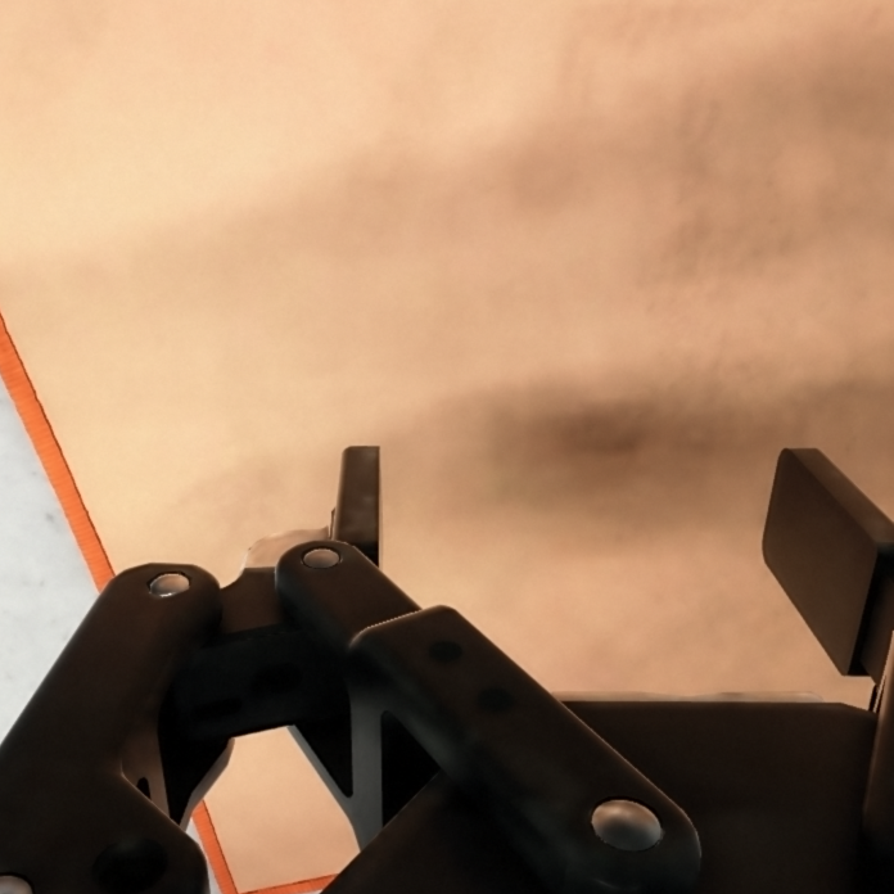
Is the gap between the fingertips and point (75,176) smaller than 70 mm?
No
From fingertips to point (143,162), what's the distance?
~103 mm
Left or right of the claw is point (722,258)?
Right
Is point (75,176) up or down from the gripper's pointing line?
Up
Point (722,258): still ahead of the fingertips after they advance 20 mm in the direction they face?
Yes
